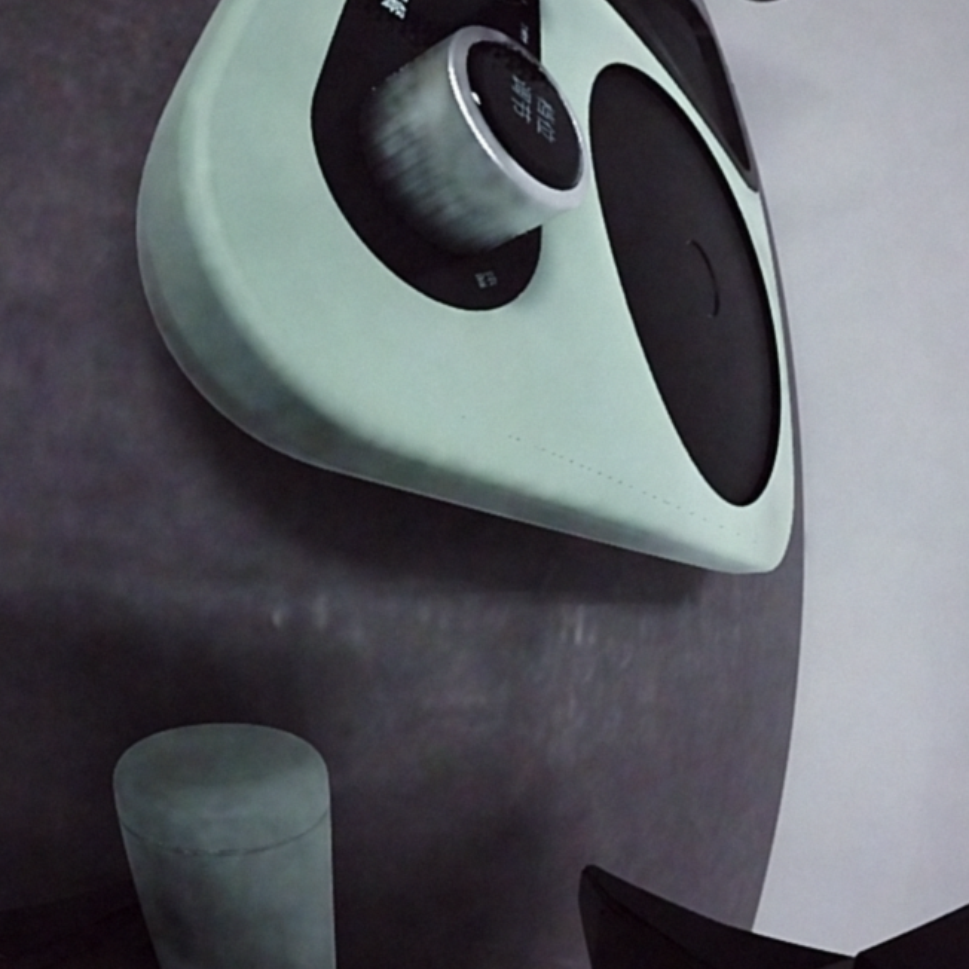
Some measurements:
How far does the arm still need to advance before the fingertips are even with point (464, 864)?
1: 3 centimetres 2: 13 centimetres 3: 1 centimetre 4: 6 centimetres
4: 6 centimetres
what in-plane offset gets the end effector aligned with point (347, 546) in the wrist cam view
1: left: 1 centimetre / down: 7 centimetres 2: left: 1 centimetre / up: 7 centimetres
2: left: 1 centimetre / up: 7 centimetres
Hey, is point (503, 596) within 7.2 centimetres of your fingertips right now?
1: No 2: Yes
1: No
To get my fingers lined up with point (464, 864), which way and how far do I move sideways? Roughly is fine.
Right: 2 centimetres
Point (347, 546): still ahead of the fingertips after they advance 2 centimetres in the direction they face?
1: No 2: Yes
2: Yes
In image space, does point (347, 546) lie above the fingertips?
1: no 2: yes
2: yes
